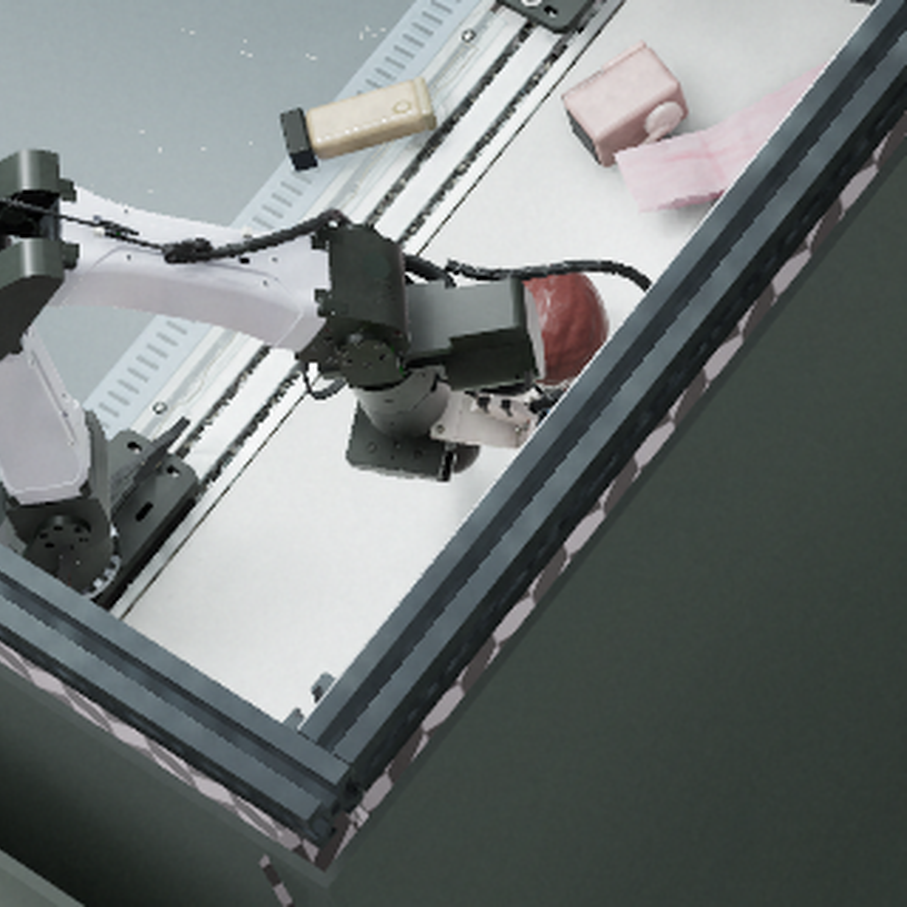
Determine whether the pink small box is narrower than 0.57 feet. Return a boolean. True
